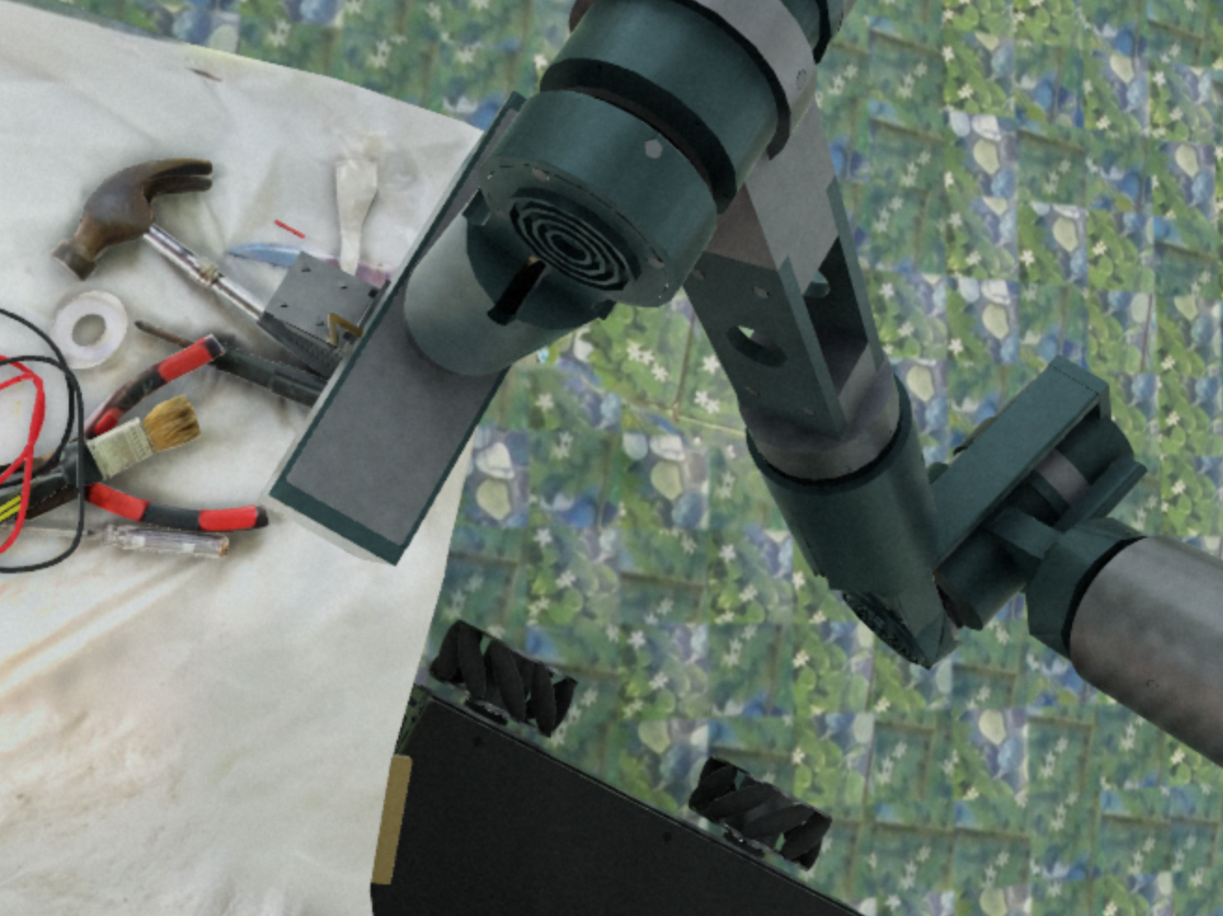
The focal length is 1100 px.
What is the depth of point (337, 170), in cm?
72.7
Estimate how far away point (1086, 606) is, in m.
0.415
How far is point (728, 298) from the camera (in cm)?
28.1
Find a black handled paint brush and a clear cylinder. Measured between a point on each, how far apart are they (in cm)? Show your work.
Black handled paint brush: pixel (172, 417), depth ≈ 67.3 cm
Clear cylinder: pixel (216, 546), depth ≈ 68.4 cm
Gap in the image plane ≈ 8.3 cm
Depth gap = 68.4 − 67.3 = 1.1 cm
Total distance = √(gap in the image plane² + depth gap²) = √(8.3² + 1.1²) = 8.4 cm
